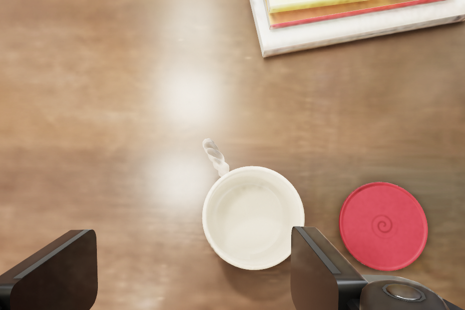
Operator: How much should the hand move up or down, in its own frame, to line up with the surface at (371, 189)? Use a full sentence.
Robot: In the gripper frame, the vertical correction needed to align with the surface at (371, 189) is 1.8 centimeters down.
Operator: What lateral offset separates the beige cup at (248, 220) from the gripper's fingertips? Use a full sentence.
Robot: Taken left-right from the claw, the beige cup at (248, 220) is located 3.5 centimeters to the right.
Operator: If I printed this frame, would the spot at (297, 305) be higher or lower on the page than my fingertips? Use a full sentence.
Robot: The spot at (297, 305) is lower in the frame.
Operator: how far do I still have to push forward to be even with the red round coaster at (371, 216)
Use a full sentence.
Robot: Looking down the gripper's axis, the fingertips are behind the red round coaster at (371, 216) by 22.3 centimeters.
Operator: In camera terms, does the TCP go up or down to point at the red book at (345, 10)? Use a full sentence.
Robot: To aim directly at the red book at (345, 10), the end effector must shift, in its own camera frame, up.
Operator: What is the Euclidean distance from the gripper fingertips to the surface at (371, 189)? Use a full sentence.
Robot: The distance from the fingertips to the surface at (371, 189) is 28.3 centimeters.
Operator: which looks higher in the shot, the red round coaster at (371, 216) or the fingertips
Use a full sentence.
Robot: In the shot, the red round coaster at (371, 216) appears higher than the fingertips.
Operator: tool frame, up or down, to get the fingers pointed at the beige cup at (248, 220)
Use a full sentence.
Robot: In the gripper's frame, the vertical direction toward the beige cup at (248, 220) is down.
